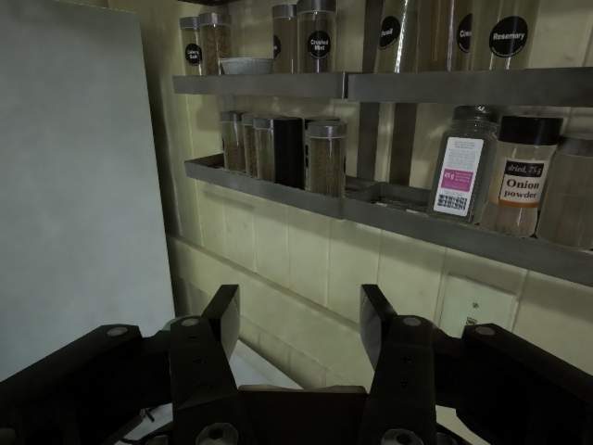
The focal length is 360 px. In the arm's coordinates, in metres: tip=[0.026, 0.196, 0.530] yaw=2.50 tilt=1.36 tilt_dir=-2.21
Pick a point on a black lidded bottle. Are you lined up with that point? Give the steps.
Black lidded bottle: at (513, 202)
Where the gripper would land, going straight down: below the image
Offset right in the image ≈ 0.187 m
Offset up in the image ≈ 0.168 m
Image right, in the arm's axes = (cos(yaw), sin(yaw)) = (cos(2.50), sin(2.50)) = (-0.801, 0.598)
Image up, in the arm's axes = (-sin(yaw), cos(yaw)) = (-0.598, -0.801)
Move = offset right × image right + offset up × image up = 0.187 × (-0.801, 0.598) + 0.168 × (-0.598, -0.801) = (-0.250, -0.023) m
Goal = tip + move = (0.026, 0.196) + (-0.250, -0.023) = (-0.224, 0.173) m
Distance to move = √((-0.250)² + (-0.023)²) = 0.251 m
Lined up (within 0.02 m)? 0.251 ≥ 0.02, so no
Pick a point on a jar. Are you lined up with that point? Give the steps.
Jar: at (309, 50)
Where the gripper would land, going straight down: below the image
Offset right in the image ≈ 0.011 m
Offset up in the image ≈ 0.316 m
Image right, in the arm's axes = (cos(yaw), sin(yaw)) = (cos(2.50), sin(2.50)) = (-0.801, 0.598)
Image up, in the arm's axes = (-sin(yaw), cos(yaw)) = (-0.598, -0.801)
Move = offset right × image right + offset up × image up = 0.011 × (-0.801, 0.598) + 0.316 × (-0.598, -0.801) = (-0.198, -0.247) m
Goal = tip + move = (0.026, 0.196) + (-0.198, -0.247) = (-0.172, -0.051) m
Distance to move = √((-0.198)² + (-0.247)²) = 0.317 m
Lined up (within 0.02 m)? 0.317 ≥ 0.02, so no
